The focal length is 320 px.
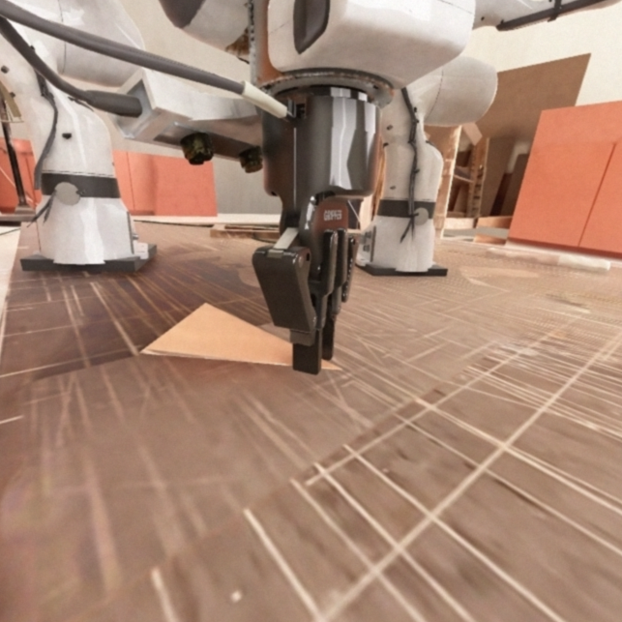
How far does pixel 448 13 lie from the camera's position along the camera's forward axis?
0.439 feet

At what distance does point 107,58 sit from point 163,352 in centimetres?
51.7

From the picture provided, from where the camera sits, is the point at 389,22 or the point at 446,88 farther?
the point at 446,88

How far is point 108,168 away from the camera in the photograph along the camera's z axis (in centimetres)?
53.0

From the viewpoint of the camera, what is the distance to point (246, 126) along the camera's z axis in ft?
0.72

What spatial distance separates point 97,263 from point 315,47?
0.53 metres

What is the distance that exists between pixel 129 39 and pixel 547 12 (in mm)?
885

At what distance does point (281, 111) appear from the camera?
0.540ft

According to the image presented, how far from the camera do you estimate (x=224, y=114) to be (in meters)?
0.20

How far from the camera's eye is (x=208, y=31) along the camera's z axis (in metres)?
0.23

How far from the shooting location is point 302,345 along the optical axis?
240 mm

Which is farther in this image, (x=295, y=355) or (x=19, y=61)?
(x=19, y=61)

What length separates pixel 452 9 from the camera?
13.4cm

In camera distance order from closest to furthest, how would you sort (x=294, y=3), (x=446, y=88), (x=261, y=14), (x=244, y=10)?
1. (x=294, y=3)
2. (x=261, y=14)
3. (x=244, y=10)
4. (x=446, y=88)

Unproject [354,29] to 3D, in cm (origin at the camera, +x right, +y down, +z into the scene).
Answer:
(1.6, -10.7, 12.7)

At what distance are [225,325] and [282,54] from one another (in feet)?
0.73

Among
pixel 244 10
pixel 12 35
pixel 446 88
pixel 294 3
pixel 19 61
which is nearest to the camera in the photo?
pixel 12 35

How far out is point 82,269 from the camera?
1.735 feet

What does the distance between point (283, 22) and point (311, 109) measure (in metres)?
0.04

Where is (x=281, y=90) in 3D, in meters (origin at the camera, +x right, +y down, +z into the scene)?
(-0.017, -0.124, 0.185)

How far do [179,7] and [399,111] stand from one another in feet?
1.58

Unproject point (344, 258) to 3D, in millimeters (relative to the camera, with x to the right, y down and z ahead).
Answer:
(24, -39, 241)

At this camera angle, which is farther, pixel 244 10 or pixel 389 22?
pixel 244 10
